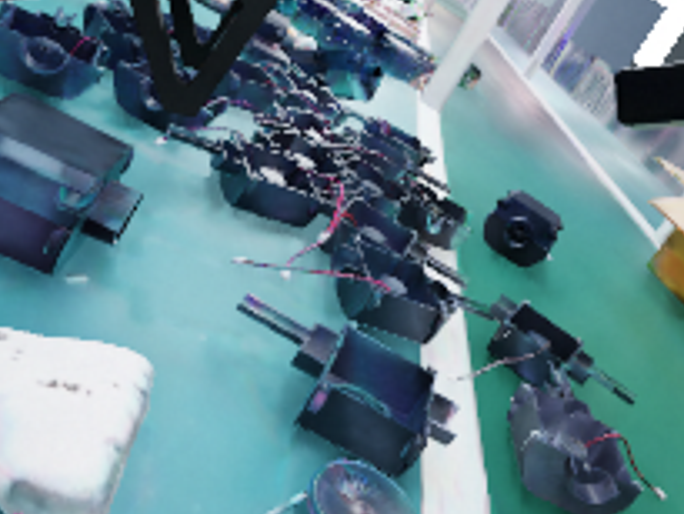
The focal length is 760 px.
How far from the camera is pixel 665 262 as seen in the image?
99.8cm

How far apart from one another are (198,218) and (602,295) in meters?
0.50

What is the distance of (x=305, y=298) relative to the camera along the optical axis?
1.525 ft

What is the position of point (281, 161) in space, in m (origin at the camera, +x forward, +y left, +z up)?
(0.568, 0.038, 0.071)

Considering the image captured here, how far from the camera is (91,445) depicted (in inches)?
9.85

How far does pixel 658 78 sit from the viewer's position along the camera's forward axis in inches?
10.81

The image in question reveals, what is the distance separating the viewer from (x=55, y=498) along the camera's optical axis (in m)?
0.24

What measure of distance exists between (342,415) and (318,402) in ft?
0.05

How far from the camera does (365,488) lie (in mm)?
316

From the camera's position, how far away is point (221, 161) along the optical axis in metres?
0.51

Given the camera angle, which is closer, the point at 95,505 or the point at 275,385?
the point at 95,505

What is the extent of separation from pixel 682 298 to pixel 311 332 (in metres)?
0.75

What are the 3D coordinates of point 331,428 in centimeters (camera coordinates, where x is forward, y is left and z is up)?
(34.9, 0.0, -7.6)

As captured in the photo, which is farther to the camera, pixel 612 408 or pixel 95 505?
pixel 612 408

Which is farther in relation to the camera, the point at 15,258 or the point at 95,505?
the point at 15,258

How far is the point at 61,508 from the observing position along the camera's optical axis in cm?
23.8

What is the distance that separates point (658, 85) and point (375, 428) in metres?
0.19
